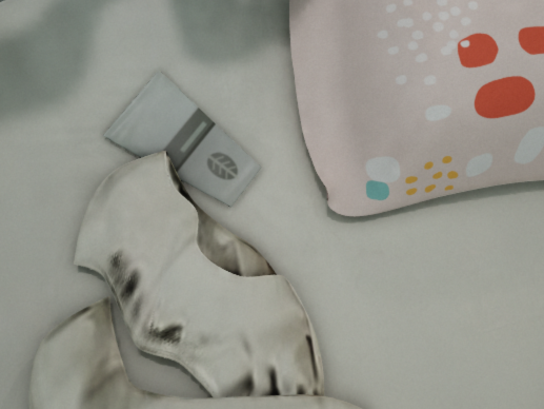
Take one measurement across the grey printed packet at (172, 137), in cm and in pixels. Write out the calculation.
Physical span ≈ 20.6 cm
Opposite edges: (131, 102), (239, 195)
Apparent span = sqrt((239 - 131)^2 + (195 - 102)^2) = 143 px
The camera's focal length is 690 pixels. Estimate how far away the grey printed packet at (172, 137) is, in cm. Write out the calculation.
Depth = focal length * physical span / apparent span = 690 * 20.6 / 143 = 99.4 cm
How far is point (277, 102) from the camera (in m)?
1.019
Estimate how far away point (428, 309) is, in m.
0.966
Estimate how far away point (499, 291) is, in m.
0.982
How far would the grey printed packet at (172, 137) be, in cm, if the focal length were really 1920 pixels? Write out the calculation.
Depth = focal length * physical span / apparent span = 1920 * 20.6 / 143 = 276.6 cm
